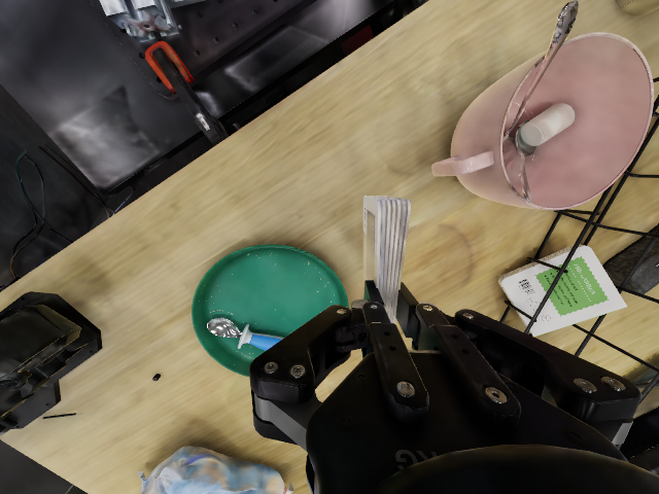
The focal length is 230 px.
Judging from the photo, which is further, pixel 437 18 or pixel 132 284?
pixel 132 284

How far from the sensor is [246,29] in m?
0.243

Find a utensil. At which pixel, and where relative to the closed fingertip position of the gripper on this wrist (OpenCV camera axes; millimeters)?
(509,144), offset (151, -144, 73)

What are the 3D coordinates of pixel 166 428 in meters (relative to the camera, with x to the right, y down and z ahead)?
(-0.243, 0.271, 0.338)

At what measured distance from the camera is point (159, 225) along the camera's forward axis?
0.257 meters

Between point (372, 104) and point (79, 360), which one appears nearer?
point (372, 104)

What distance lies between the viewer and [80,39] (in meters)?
0.243

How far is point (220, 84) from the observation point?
0.267m

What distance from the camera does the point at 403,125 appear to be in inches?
9.82

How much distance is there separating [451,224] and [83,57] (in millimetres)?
459

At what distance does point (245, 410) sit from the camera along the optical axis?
341 millimetres

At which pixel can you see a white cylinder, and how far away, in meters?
(531, 129), 0.229 meters

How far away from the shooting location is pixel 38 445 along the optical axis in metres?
0.327

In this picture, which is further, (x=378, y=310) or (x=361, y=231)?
(x=361, y=231)

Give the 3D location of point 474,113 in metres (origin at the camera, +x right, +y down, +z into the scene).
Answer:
(0.132, -0.121, 0.207)

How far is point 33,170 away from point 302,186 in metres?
1.300

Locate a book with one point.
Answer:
(394, 215)

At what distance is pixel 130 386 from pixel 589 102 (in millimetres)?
619

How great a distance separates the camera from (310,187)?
0.852 feet

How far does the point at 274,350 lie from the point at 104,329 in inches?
13.16

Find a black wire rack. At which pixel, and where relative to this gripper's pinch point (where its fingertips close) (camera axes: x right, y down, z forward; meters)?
(610, 202), offset (0.322, -0.092, 0.124)
